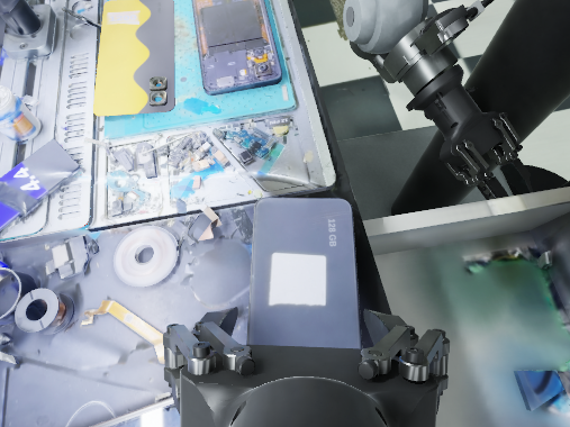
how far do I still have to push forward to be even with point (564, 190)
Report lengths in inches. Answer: 4
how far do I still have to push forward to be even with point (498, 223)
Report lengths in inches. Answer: 5
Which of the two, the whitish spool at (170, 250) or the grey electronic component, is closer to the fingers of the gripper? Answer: whitish spool
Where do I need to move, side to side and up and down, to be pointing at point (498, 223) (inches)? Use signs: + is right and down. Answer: 8, -2
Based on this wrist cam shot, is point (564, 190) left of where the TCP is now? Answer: No
